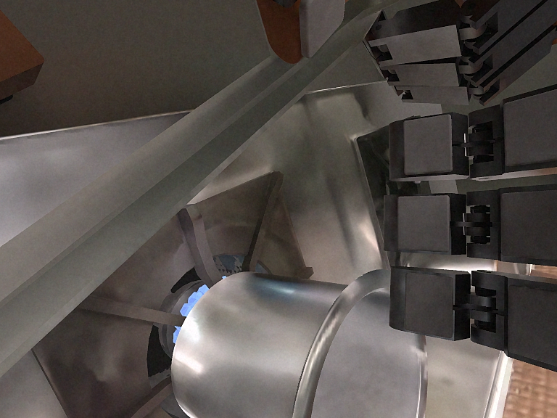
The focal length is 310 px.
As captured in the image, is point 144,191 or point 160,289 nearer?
point 144,191

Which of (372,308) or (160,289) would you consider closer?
(372,308)

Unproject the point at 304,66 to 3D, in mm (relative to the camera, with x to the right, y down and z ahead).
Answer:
(14, -75, 164)

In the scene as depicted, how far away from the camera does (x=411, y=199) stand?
0.148m

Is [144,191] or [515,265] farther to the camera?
[515,265]

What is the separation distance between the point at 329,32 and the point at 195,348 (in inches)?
12.64

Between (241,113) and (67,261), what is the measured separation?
0.265ft

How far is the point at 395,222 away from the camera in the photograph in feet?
0.505

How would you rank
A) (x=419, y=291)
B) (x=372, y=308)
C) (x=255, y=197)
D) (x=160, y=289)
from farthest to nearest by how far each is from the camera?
(x=255, y=197) → (x=160, y=289) → (x=372, y=308) → (x=419, y=291)

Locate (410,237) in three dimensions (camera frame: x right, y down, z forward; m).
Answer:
(0.063, 0.014, 0.148)

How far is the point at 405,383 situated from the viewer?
33.4 cm

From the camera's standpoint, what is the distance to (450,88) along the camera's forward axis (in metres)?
0.270

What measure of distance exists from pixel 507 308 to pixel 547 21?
0.232 meters

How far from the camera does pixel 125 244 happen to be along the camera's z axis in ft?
0.313

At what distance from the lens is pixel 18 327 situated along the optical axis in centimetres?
7.9

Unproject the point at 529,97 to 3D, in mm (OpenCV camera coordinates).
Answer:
(98, -43, 117)

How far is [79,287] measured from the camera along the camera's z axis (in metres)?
0.087

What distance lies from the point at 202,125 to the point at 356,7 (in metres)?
0.144

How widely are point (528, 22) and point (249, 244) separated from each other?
39.2cm

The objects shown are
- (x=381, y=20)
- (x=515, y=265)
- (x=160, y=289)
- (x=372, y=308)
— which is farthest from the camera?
(x=515, y=265)

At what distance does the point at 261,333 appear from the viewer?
286mm

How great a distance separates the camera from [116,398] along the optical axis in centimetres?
34.3
